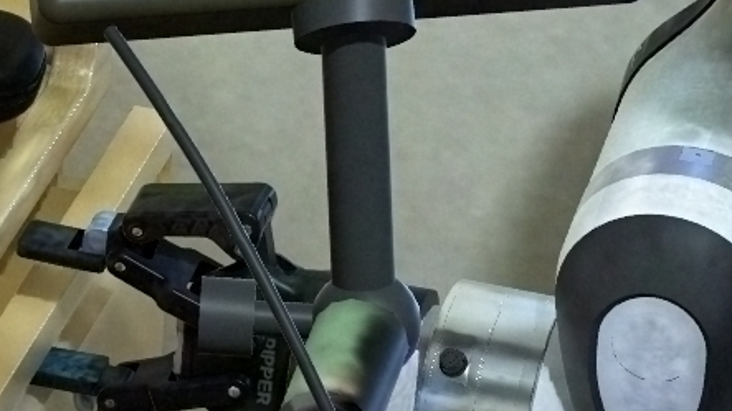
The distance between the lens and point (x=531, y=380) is 266 centimeters.
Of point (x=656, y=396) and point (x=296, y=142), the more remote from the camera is point (x=296, y=142).
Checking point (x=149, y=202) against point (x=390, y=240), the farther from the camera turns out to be point (x=149, y=202).
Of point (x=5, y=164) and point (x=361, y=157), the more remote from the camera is point (x=5, y=164).
